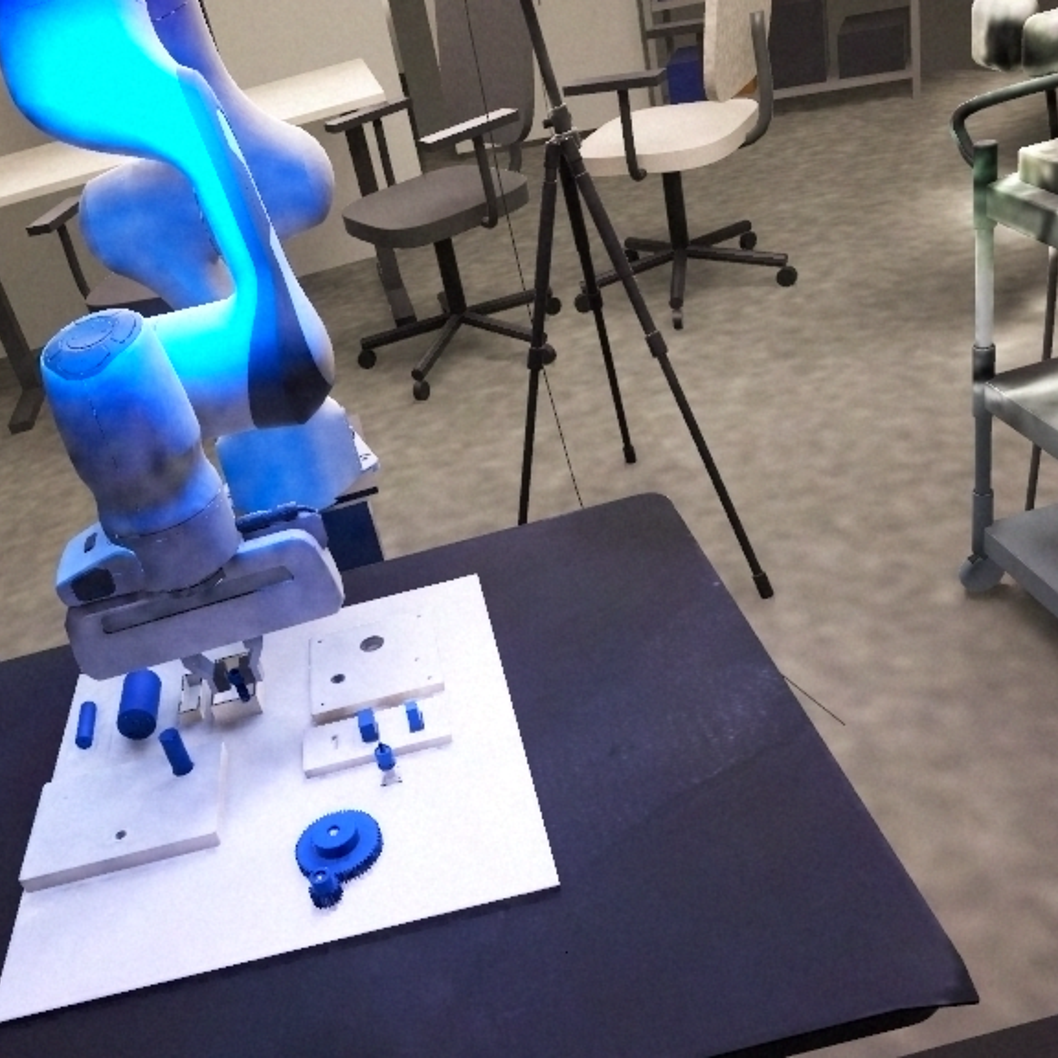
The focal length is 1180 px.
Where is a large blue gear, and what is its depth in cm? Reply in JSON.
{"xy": [355, 840], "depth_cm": 81.4}
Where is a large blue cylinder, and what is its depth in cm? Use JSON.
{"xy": [146, 708], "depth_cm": 98.5}
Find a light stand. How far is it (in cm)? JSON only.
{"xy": [572, 164], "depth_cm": 204.4}
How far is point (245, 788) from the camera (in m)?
0.91
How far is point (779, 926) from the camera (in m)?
0.70
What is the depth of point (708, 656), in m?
0.93
